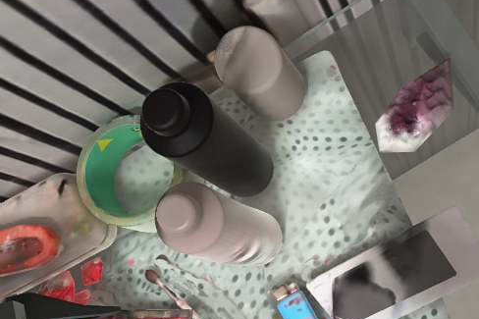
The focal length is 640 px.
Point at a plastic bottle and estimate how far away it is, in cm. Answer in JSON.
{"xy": [198, 207], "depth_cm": 37.3}
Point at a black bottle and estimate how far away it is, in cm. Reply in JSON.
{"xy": [166, 112], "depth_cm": 35.9}
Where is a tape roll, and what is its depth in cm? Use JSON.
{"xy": [114, 145], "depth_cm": 52.9}
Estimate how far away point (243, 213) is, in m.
0.42
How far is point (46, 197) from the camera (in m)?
0.50
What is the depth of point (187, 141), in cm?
37.4
